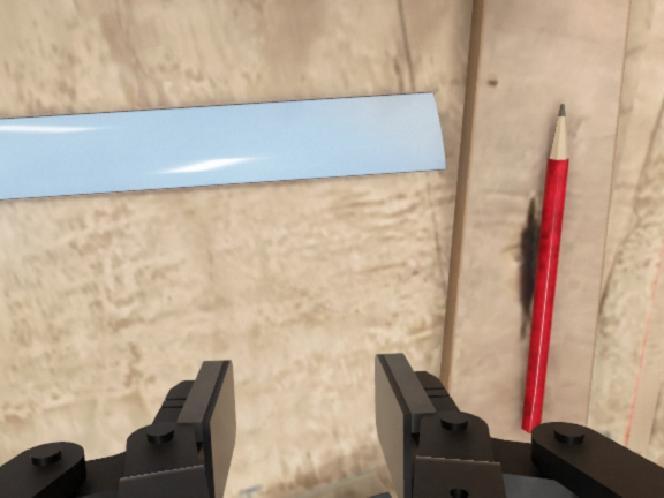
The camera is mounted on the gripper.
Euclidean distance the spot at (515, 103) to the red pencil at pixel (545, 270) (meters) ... 0.077
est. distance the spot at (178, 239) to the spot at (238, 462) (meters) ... 0.131
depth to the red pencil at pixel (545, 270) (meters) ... 0.286
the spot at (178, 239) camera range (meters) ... 0.297
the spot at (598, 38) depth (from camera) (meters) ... 0.266
